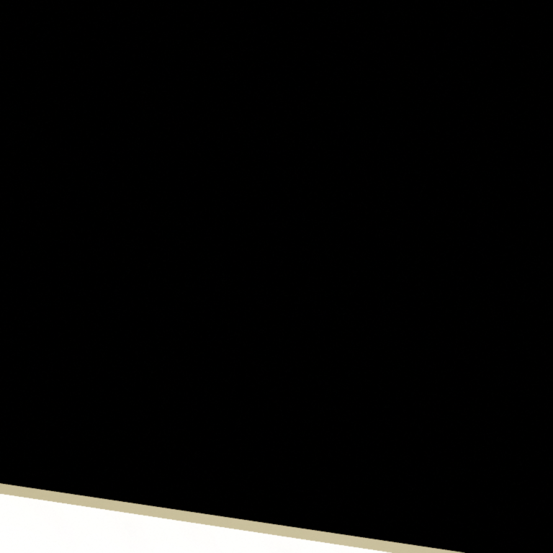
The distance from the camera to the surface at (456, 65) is 3.27 meters.
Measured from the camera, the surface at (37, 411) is 3.58 meters away.
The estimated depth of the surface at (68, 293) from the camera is 3.53 meters.
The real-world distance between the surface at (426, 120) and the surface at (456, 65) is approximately 0.10 meters.
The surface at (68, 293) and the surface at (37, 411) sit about 0.21 meters from each other.
